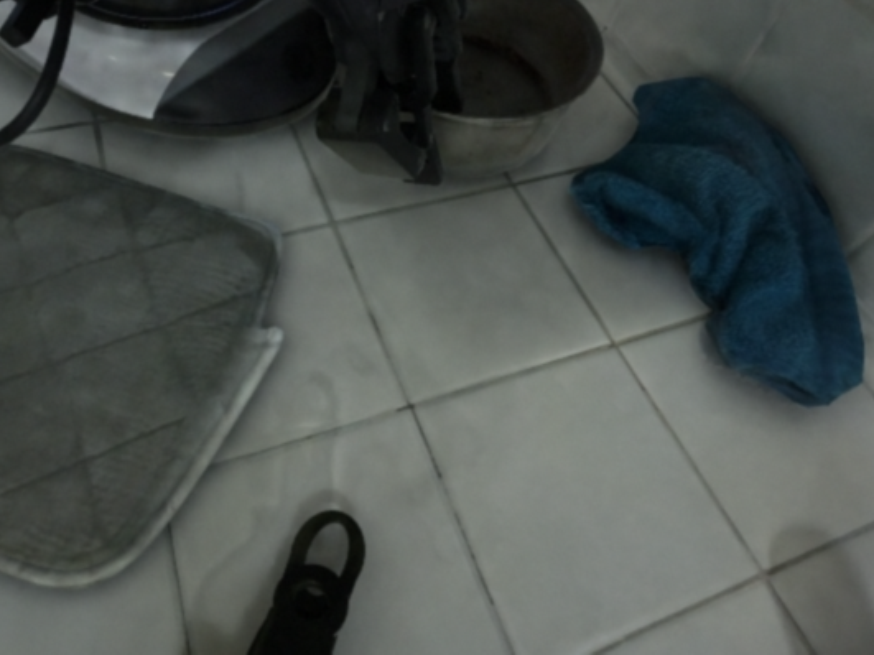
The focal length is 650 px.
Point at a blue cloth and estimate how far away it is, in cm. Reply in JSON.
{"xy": [781, 267], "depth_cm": 32.4}
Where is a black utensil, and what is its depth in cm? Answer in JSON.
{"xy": [278, 632], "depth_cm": 19.5}
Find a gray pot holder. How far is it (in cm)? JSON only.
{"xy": [102, 369], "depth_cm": 27.8}
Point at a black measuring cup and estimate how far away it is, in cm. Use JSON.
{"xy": [313, 527], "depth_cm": 22.4}
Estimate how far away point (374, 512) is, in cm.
26.7
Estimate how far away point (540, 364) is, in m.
0.314
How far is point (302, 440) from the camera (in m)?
0.282
